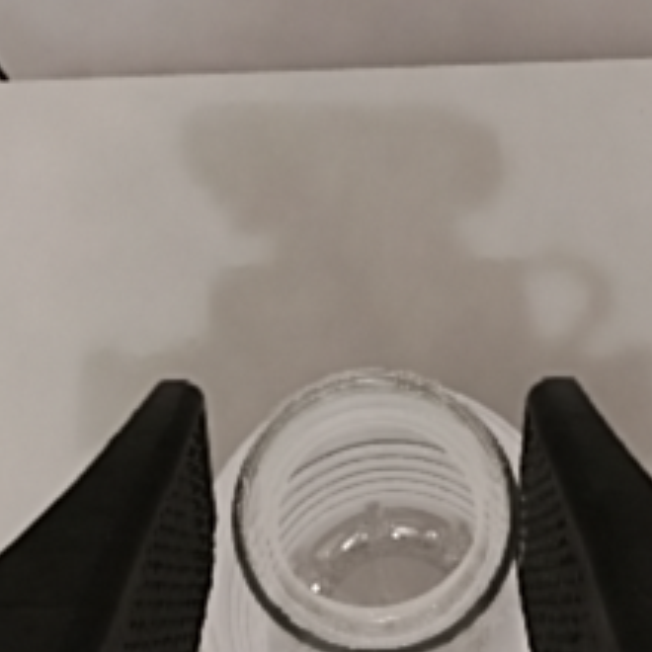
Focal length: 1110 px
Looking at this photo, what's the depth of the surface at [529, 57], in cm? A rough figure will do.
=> I'd estimate 32 cm.
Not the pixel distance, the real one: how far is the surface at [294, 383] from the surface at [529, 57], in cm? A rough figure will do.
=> I'd say 12 cm.
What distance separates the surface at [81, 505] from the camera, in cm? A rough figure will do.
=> Roughly 10 cm.
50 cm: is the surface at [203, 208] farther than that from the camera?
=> No
